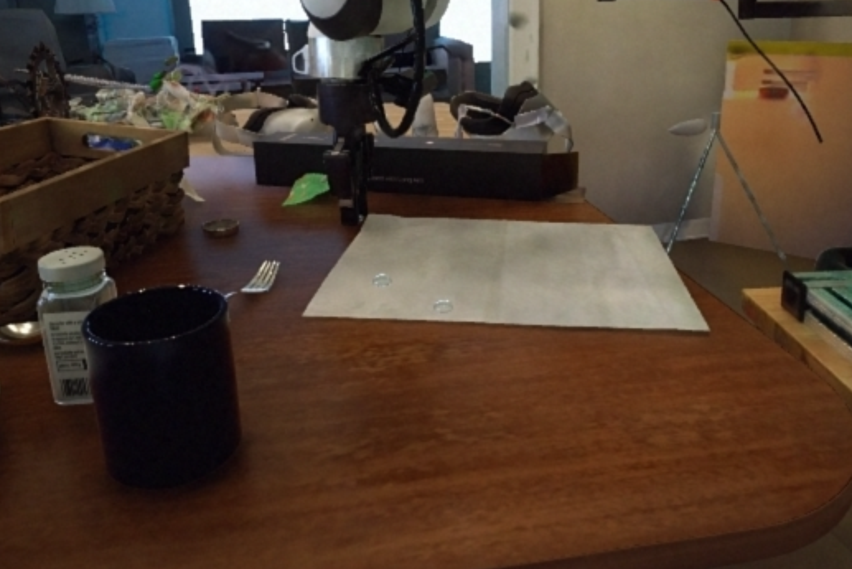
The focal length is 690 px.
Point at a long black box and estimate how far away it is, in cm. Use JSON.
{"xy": [444, 165], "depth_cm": 96.0}
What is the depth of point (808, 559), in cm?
131.9
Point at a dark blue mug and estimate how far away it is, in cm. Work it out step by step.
Pixel: (178, 388)
Opposite edges: (149, 288), (183, 484)
Span in the image = √((183 - 149)² + (484 - 288)²) = 199 px
Physical span ≈ 12.1 cm
Depth = focal length × physical span / span in the image = 690 × 12.1 / 199 = 42.0 cm
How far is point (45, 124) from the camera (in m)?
0.853
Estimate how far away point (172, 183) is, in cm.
82.2
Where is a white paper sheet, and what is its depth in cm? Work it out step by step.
Pixel: (607, 268)
Opposite edges: (336, 265), (680, 278)
Span in the image = √((680 - 336)² + (278 - 265)²) = 344 px
Physical span ≈ 35.0 cm
Depth = focal length × physical span / span in the image = 690 × 35.0 / 344 = 70.2 cm
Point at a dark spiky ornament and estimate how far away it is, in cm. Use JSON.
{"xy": [60, 91], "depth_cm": 95.2}
